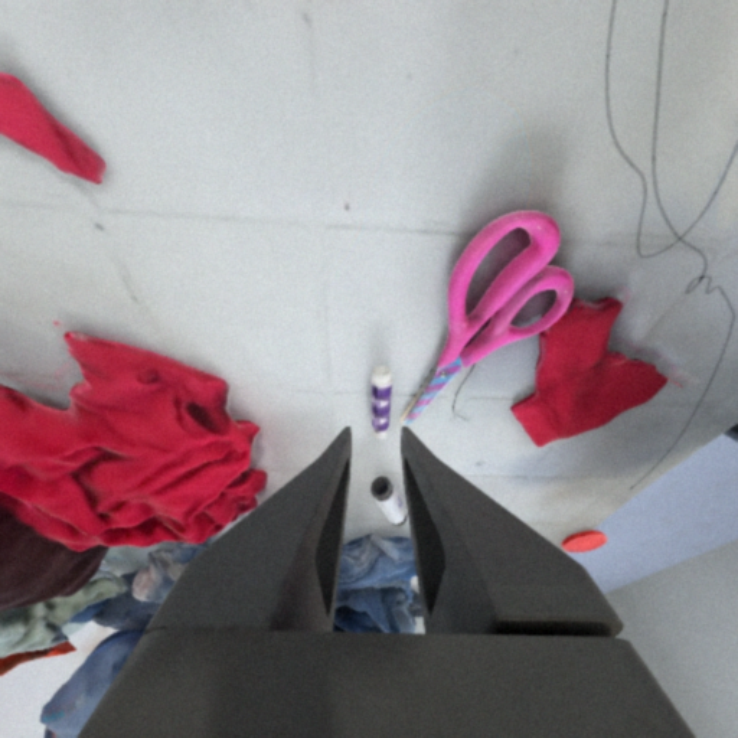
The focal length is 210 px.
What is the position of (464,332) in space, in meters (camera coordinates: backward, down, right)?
(-0.111, -0.019, 0.050)

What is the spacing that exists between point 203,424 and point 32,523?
17.4 centimetres

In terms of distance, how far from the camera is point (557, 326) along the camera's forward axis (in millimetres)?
113

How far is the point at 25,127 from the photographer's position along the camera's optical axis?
0.238ft

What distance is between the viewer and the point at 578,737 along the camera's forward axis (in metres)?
0.02

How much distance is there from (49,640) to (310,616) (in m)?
0.45

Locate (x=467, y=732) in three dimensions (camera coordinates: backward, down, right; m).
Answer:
(-0.024, 0.041, 0.011)

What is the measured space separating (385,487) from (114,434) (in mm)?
203

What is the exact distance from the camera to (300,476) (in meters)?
0.06

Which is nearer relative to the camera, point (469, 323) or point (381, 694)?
point (381, 694)

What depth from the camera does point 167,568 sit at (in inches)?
9.74

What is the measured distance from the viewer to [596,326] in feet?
0.37

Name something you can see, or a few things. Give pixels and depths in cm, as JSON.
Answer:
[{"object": "purple thread spool", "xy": [384, 405], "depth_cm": 13.5}, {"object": "small red scrap", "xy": [72, 153], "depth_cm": 7.7}, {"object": "orange garment", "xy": [67, 647], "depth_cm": 27.8}, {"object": "crumpled red shirt", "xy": [156, 450], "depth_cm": 13.7}, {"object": "pink scissors", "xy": [502, 307], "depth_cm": 10.5}, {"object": "round red disc", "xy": [585, 539], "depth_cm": 26.6}]

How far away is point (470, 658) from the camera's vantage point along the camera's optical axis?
2.8 centimetres

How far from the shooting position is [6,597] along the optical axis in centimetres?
17.1

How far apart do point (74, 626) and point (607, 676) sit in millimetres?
601

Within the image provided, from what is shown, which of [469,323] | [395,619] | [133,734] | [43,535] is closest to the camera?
[133,734]

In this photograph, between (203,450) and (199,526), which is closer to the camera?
(203,450)
